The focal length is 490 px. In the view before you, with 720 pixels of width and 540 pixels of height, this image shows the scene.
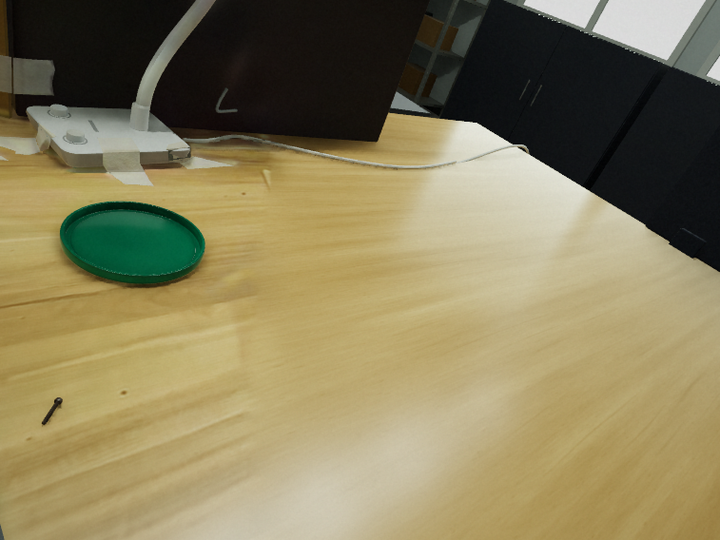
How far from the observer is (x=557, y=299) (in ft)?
1.574

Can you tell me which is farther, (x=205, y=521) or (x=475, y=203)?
(x=475, y=203)

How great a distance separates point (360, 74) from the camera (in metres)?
0.604

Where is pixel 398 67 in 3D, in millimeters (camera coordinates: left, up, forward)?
(-49, 262, 633)

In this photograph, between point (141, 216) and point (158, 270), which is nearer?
point (158, 270)

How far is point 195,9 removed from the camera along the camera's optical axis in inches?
16.46

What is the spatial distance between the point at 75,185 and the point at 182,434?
233 mm

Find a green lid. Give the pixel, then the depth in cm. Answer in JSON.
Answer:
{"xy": [93, 232], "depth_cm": 32.1}

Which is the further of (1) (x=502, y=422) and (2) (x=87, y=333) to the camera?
(1) (x=502, y=422)

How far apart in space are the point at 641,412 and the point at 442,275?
0.613 ft

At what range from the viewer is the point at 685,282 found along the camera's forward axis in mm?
650

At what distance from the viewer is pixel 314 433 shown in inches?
10.03

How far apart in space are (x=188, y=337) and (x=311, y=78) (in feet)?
1.277

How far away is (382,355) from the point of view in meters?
0.324

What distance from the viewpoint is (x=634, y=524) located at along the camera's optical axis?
0.278m

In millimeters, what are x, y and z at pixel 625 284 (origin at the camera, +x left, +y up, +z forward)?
(-310, -17, 572)

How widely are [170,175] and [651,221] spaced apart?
741 millimetres

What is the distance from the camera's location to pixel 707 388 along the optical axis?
435 millimetres
